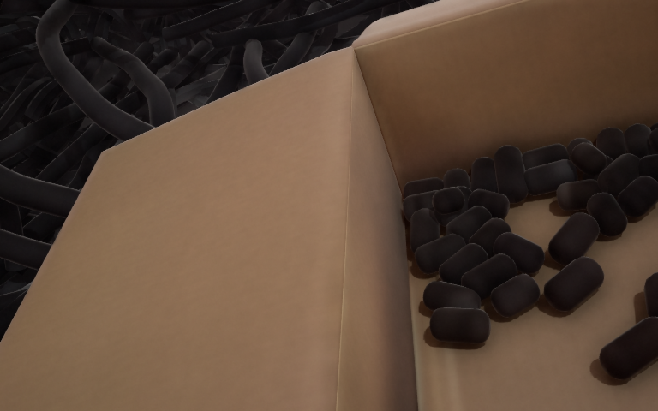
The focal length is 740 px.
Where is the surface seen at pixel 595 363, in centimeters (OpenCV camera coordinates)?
(11.0, 6.5, 30.3)

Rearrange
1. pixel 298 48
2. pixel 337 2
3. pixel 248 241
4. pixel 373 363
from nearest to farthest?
pixel 373 363 → pixel 248 241 → pixel 298 48 → pixel 337 2

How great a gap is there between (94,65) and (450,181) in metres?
0.449

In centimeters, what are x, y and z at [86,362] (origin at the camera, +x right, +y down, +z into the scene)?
(-8.8, 5.7, 26.7)

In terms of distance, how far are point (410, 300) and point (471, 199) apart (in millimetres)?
64

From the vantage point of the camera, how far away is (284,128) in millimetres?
339

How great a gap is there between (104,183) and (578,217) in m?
0.237

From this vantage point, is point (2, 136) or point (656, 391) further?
point (2, 136)

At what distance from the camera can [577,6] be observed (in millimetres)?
361

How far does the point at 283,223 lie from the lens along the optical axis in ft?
0.921

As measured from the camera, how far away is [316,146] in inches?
12.36

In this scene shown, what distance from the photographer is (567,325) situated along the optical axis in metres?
0.323

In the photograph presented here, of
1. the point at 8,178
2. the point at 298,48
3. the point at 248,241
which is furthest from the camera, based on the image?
the point at 298,48

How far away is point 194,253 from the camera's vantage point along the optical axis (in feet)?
0.959

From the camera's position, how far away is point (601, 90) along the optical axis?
38.7 cm

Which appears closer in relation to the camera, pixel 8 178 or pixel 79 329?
pixel 79 329

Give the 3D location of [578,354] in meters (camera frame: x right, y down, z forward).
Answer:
(0.105, 0.063, 0.309)

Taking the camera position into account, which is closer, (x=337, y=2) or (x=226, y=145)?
(x=226, y=145)

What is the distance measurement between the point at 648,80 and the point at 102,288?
11.32 inches

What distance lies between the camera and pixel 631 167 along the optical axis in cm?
36.4

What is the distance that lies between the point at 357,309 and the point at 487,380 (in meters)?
0.094

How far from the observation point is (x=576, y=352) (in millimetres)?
311

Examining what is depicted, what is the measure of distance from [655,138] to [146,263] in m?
0.251
